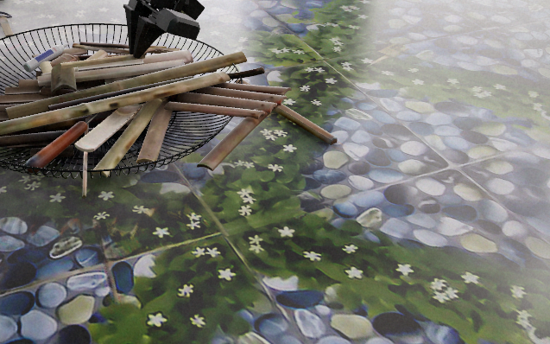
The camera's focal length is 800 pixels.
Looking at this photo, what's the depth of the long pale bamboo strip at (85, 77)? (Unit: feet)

4.3

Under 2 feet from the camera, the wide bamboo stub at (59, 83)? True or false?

False

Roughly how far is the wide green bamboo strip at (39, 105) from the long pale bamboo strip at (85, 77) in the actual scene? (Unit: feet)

0.3

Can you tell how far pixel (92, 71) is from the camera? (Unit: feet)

4.4

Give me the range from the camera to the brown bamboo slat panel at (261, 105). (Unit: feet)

4.0

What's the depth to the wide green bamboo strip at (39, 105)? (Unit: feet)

4.1

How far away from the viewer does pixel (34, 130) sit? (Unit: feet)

3.9

